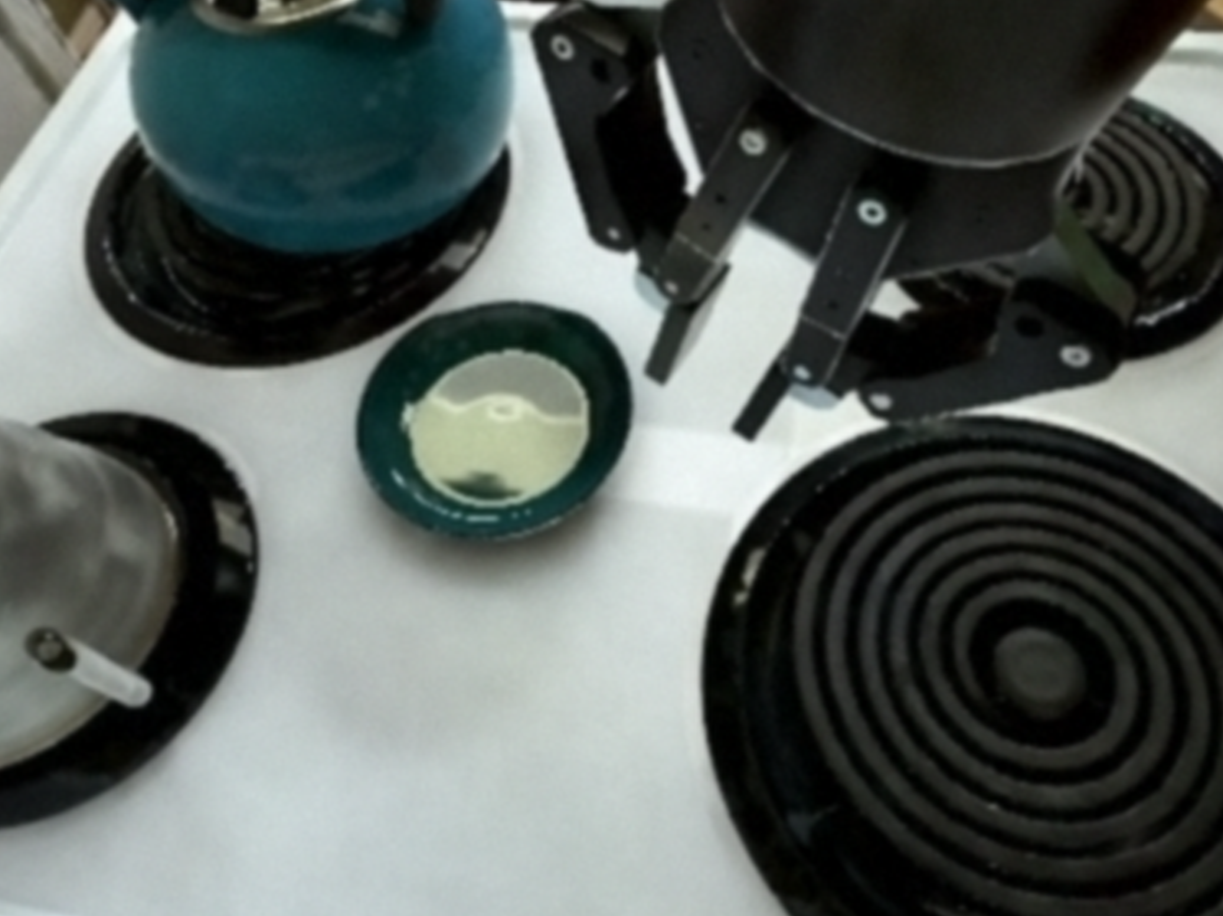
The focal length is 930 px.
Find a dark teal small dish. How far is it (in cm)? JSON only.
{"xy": [528, 374], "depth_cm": 45.4}
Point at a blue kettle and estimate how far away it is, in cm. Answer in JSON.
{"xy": [358, 165], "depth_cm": 43.8}
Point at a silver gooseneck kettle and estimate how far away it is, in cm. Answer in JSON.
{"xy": [40, 623], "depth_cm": 34.2}
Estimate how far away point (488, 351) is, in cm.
46.3
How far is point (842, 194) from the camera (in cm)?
18.1
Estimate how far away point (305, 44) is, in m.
0.426
